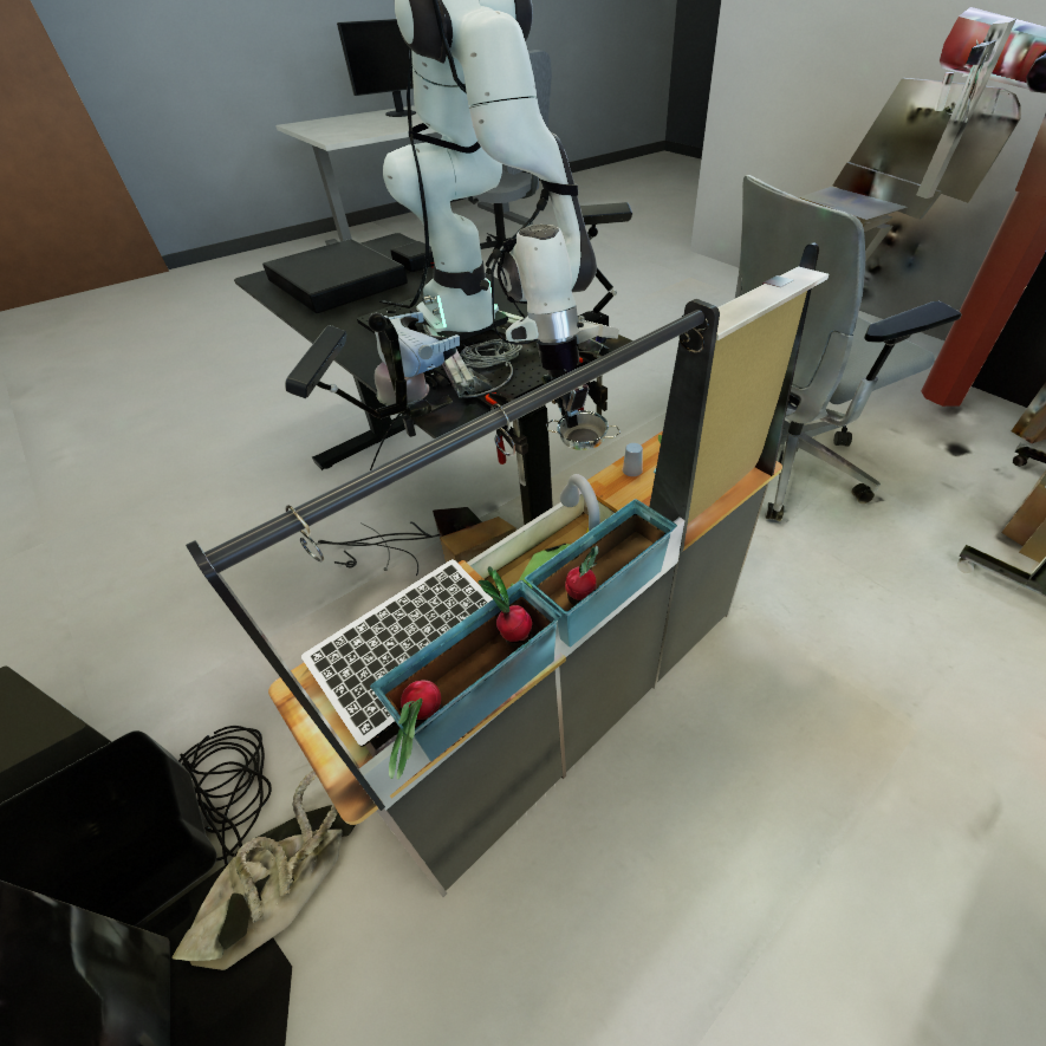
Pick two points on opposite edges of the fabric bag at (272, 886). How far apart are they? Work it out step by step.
Real size ≈ 18.4 cm
Opposite edges: (234, 857), (301, 907)
Size in the image = √((301 - 234)² + (907 - 857)²) = 84 px
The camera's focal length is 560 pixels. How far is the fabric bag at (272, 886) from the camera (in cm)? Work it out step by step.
Distance = focal length × real size / size in the image = 560 × 18.4 / 84 = 122.7 cm
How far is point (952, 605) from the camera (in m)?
1.729
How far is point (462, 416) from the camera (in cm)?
122.0
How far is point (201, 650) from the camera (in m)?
1.620
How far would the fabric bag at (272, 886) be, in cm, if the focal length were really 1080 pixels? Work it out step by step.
Distance = focal length × real size / size in the image = 1080 × 18.4 / 84 = 236.6 cm
